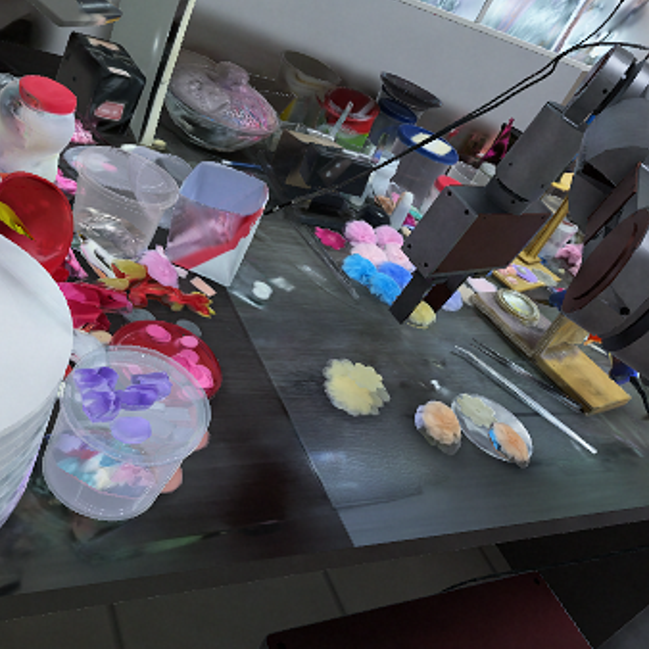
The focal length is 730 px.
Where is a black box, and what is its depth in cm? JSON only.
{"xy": [85, 70], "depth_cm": 90.3}
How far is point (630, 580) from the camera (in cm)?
148.4
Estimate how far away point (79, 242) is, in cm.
72.8
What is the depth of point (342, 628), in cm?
105.0
